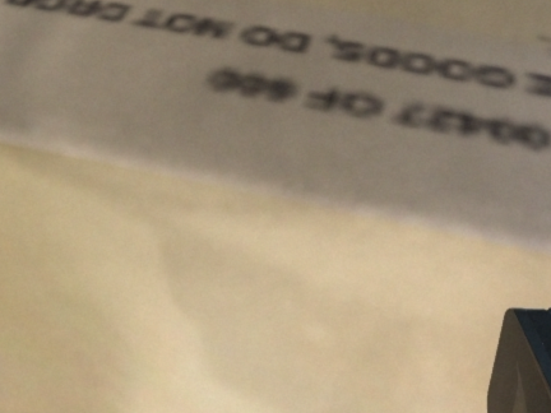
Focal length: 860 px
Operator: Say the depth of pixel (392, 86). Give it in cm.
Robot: ~19.6cm
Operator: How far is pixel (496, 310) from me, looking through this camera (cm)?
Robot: ~17.1cm
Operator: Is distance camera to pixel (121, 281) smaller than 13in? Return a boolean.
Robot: true
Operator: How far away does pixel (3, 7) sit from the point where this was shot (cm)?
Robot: ~21.5cm
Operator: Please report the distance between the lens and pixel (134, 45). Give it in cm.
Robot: ~20.4cm
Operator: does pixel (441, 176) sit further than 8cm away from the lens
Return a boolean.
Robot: true
